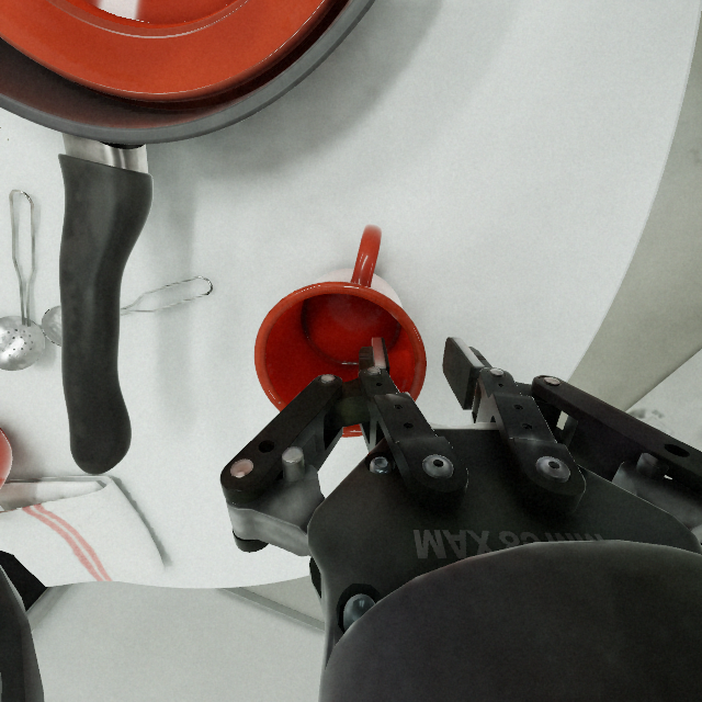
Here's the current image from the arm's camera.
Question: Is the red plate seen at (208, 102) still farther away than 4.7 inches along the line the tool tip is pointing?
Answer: no

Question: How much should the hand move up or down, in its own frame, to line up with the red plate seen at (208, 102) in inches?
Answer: up 4.8 inches

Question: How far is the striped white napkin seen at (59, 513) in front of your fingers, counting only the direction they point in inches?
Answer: 2.6 inches

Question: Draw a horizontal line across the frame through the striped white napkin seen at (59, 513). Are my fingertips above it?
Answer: yes

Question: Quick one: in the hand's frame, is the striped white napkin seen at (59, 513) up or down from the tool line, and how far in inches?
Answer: down 9.0 inches

